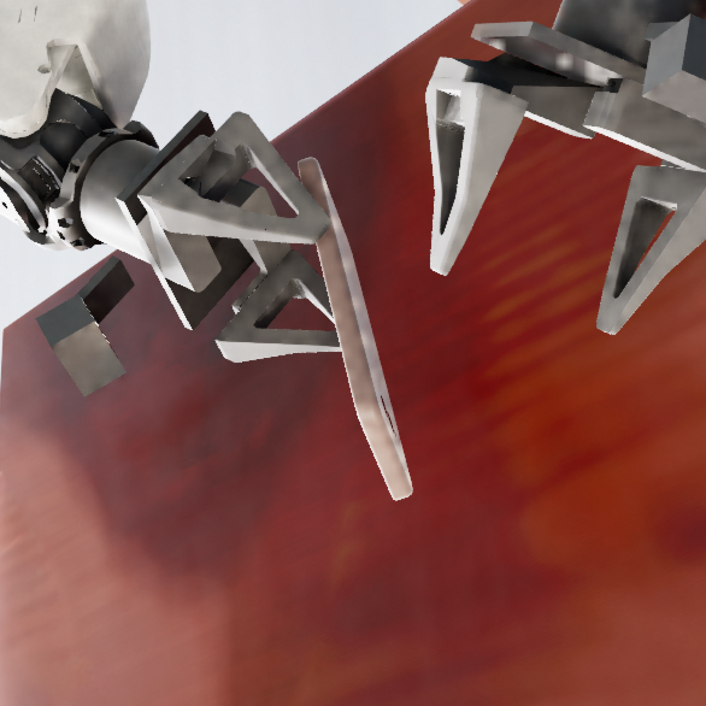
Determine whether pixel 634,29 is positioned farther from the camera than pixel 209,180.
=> No.
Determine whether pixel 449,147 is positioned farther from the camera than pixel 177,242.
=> No.
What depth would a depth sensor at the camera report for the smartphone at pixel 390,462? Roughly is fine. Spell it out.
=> Sixty-four centimetres.
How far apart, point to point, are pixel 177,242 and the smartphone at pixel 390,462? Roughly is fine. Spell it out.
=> Sixteen centimetres.
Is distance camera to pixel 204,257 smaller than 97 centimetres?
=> Yes.
